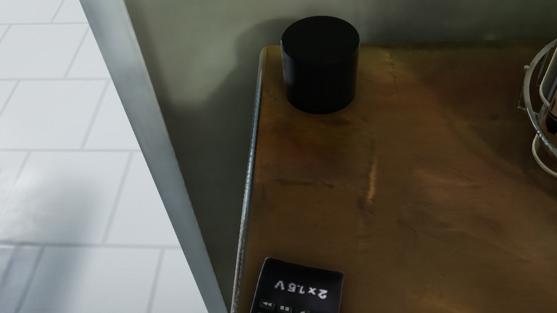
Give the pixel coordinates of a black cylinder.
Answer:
[307,77]

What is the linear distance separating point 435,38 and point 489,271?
230mm

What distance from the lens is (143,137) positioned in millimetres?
567

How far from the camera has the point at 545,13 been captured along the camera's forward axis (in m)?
0.420

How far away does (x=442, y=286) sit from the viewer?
283 millimetres

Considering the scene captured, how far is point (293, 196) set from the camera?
1.080 feet

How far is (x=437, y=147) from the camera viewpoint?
34.8 cm

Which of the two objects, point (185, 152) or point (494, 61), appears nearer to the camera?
point (494, 61)

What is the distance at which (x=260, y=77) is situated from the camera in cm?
40.9

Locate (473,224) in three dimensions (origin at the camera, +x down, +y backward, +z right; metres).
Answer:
(0.041, -0.307, 0.116)

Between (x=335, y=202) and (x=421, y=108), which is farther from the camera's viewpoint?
(x=421, y=108)

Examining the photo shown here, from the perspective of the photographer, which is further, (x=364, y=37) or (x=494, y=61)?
(x=364, y=37)

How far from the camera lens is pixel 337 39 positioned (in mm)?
353

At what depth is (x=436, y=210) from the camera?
31.5cm

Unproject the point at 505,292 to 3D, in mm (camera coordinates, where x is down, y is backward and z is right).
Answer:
(73, -278, 122)

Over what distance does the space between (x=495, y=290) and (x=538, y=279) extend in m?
0.025

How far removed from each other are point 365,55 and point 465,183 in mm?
142

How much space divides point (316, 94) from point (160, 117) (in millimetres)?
235

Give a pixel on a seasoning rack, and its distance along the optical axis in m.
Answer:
[541, 53], 0.328 m
